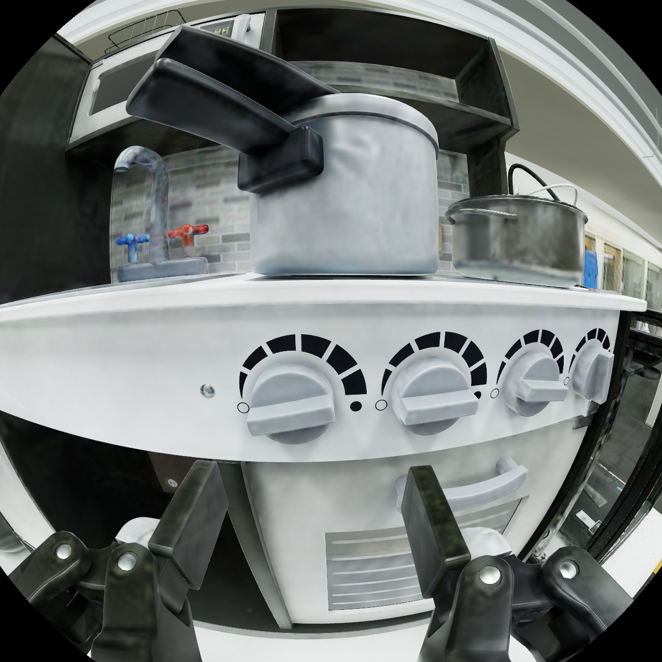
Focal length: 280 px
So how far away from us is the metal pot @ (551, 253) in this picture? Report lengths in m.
Approximately 0.132m.
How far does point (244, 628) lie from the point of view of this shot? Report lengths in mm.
Looks like 213mm.
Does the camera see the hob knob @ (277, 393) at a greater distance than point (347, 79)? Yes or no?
No
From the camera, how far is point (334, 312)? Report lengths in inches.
That's 5.0in.
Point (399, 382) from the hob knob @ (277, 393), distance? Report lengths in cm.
~5.8cm
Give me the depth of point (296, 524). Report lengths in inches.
That's 6.6in.
